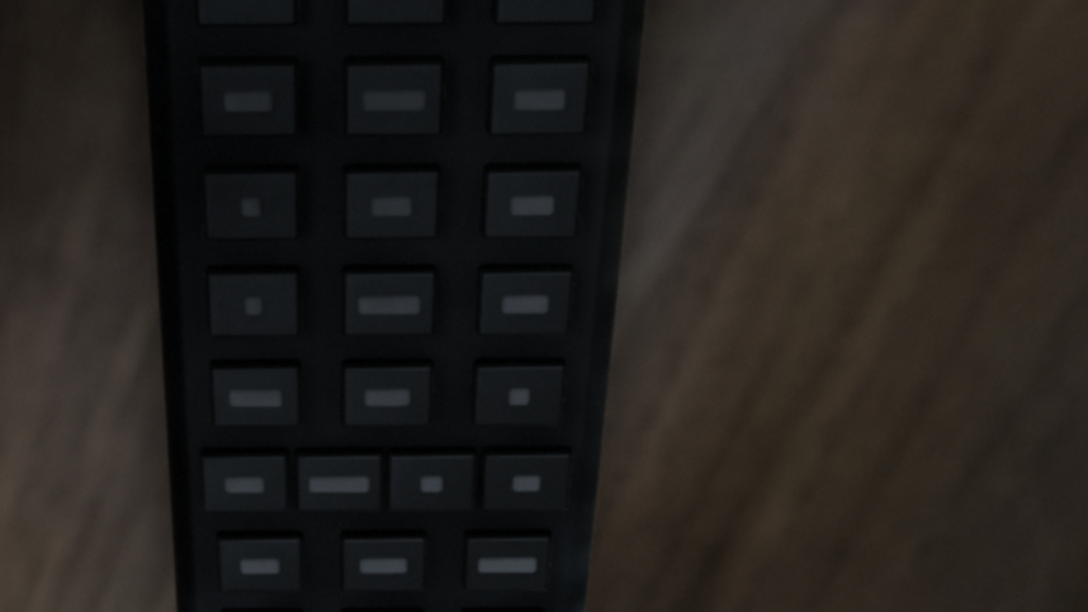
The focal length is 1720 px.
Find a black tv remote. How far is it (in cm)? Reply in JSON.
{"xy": [345, 425], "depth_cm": 15.7}
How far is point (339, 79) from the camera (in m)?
0.14
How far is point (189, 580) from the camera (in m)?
0.17
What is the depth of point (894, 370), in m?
0.18
